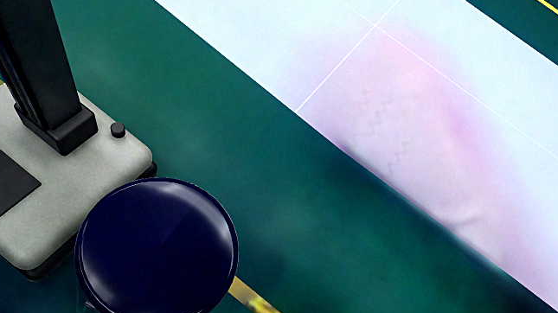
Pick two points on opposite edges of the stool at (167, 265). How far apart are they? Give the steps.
Physical span ≈ 30.6 cm
Endpoints: (83, 220), (224, 296)
Apparent span = √((224 - 83)² + (296 - 220)²) = 160 px
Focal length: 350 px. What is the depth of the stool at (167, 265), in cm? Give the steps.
Distance from the camera = focal length · physical span / apparent span = 350 · 30.6 / 160 = 66.9 cm
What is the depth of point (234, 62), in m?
1.51
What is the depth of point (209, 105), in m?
1.39
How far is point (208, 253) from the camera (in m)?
0.69
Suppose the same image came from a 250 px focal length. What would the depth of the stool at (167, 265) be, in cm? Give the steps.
Distance from the camera = focal length · physical span / apparent span = 250 · 30.6 / 160 = 47.8 cm
